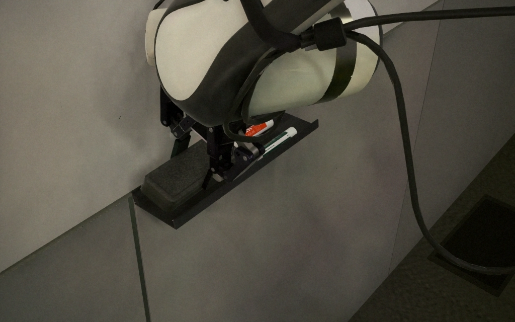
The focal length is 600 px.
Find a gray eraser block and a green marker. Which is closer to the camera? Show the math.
Gray eraser block: pixel (171, 181), depth ≈ 69.2 cm
Green marker: pixel (283, 138), depth ≈ 87.1 cm
Comparison: 69.2 < 87.1
Closer: gray eraser block
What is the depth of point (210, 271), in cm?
100.6
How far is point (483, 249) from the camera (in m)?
1.969
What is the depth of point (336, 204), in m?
1.320
